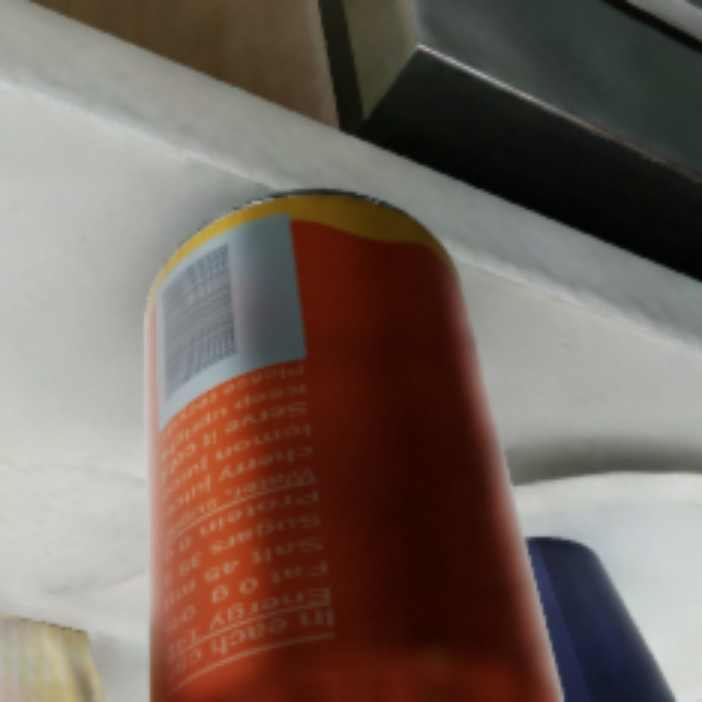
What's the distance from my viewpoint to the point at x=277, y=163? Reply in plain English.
Measured from the camera, the point at x=277, y=163 is 22.4 centimetres away.
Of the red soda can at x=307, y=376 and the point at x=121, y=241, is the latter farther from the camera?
yes
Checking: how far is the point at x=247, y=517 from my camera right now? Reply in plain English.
The image puts the point at x=247, y=517 at a depth of 16.4 centimetres.
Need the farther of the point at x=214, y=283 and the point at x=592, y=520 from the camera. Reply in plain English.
Between the point at x=592, y=520 and the point at x=214, y=283, the one that lies farther from the camera is the point at x=592, y=520.
